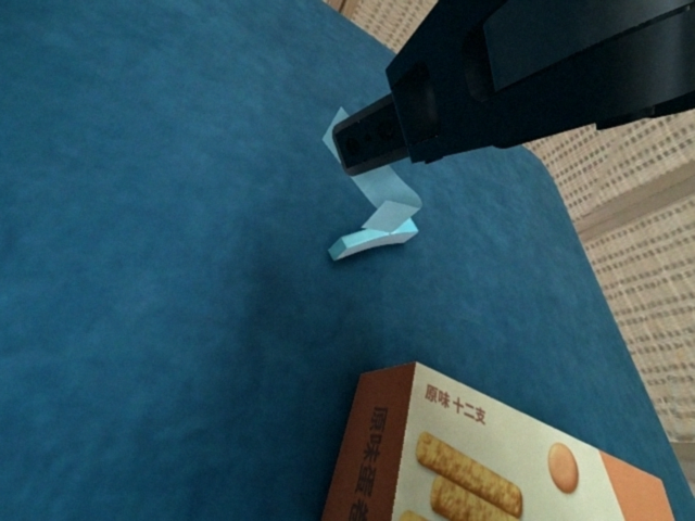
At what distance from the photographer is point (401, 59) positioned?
63 mm

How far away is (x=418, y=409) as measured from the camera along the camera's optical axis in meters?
0.124

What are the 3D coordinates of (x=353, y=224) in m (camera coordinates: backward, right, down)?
(-0.226, 0.005, -0.029)

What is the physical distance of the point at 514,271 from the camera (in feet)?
1.060

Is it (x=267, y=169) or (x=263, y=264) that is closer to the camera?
(x=263, y=264)

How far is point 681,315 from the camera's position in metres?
0.582

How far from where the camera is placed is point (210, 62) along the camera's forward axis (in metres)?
0.222

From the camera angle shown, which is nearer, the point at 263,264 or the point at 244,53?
the point at 263,264

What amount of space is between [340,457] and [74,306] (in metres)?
0.139

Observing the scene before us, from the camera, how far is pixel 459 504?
4.54 inches

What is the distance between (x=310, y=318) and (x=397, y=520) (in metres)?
0.100

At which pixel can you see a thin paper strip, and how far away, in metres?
(388, 186), 0.124 metres

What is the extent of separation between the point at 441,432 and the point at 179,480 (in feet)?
0.359

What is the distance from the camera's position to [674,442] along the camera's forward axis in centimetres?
59.0

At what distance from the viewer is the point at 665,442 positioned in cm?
33.1

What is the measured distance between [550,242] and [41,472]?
51.7cm

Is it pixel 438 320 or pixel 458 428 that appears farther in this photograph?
pixel 438 320

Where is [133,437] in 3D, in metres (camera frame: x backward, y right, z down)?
(-0.112, -0.085, 0.070)
